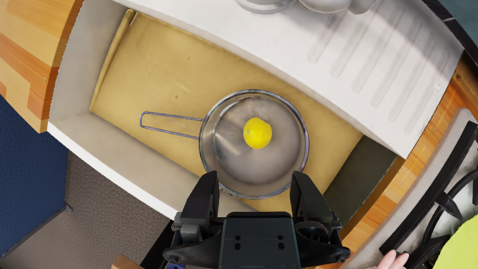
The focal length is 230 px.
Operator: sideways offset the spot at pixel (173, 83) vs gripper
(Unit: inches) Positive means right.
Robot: -3.7
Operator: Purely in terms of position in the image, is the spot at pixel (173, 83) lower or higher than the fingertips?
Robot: higher
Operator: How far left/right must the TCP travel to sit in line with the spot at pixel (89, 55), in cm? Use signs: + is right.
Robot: -18.9
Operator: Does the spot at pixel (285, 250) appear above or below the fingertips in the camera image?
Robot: below
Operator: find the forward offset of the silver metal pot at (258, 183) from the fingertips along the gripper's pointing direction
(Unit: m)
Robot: 0.070
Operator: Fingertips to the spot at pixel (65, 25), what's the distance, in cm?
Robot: 23.2
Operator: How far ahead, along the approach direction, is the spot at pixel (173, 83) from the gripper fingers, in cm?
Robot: 11.8
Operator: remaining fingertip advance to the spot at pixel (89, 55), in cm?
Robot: 9.6
